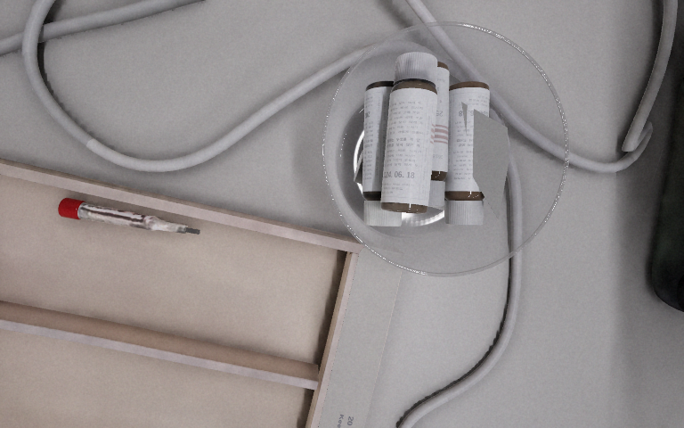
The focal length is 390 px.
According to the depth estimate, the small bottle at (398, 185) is 18.5 cm from the camera.
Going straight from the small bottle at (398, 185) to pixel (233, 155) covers 11.6 cm.
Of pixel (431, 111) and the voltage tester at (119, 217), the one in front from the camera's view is pixel (431, 111).
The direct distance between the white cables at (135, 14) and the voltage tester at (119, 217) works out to 12.2 cm.
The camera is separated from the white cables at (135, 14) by 23.3 cm.
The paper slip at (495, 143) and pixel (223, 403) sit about 23.1 cm from each other.
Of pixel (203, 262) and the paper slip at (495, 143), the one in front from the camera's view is the paper slip at (495, 143).
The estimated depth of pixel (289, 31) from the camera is 24.6 cm.
